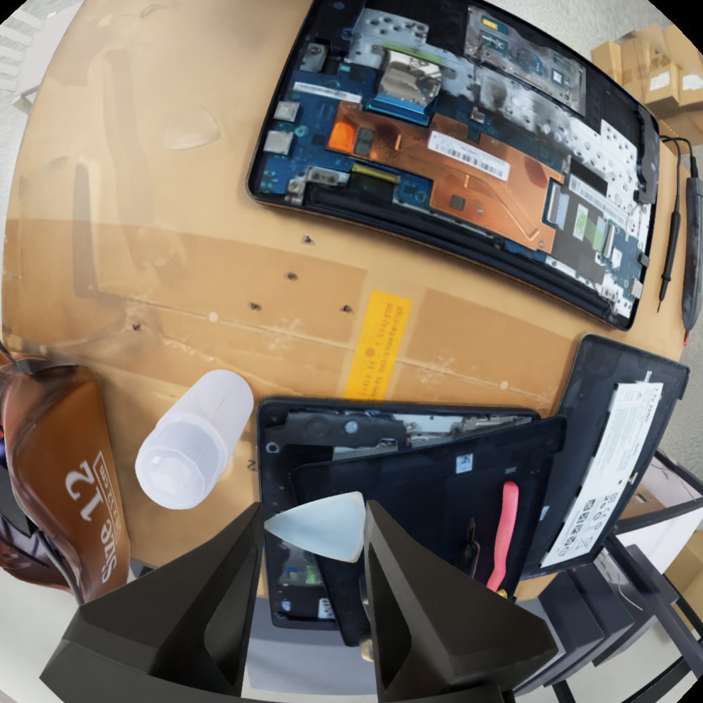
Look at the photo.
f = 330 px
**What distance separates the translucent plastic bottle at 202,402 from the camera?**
0.149m.

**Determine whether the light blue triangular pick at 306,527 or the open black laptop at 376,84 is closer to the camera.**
The light blue triangular pick.

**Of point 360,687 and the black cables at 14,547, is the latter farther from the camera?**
No.

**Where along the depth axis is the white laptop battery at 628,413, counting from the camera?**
0.228m.

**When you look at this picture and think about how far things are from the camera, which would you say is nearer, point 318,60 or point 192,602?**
Point 192,602.

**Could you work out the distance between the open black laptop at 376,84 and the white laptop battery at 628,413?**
0.329m.

